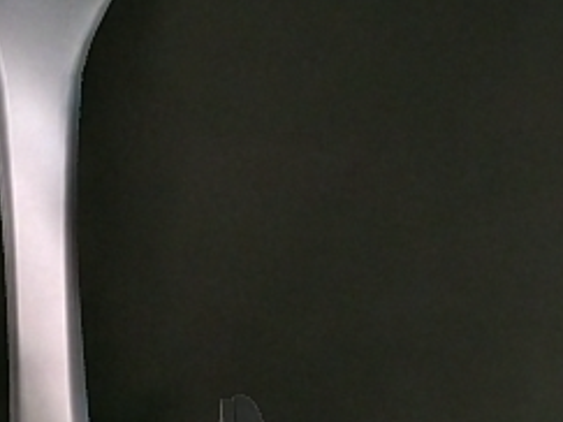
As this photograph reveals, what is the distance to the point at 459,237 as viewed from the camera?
0.516ft

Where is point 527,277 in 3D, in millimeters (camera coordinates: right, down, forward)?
(23, 6, 160)

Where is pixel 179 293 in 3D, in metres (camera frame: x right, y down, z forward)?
(-0.010, 0.008, 0.159)

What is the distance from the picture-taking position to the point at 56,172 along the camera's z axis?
14.1cm

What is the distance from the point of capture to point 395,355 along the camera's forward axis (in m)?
0.165

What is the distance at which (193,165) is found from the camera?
5.93 inches

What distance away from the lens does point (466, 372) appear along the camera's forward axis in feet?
0.546

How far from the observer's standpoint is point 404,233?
15.6 cm

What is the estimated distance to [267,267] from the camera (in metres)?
0.158

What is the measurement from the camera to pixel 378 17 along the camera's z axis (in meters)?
0.144

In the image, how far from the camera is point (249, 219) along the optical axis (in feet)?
0.506

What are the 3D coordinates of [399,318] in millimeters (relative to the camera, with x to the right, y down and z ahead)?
(11, 10, 162)
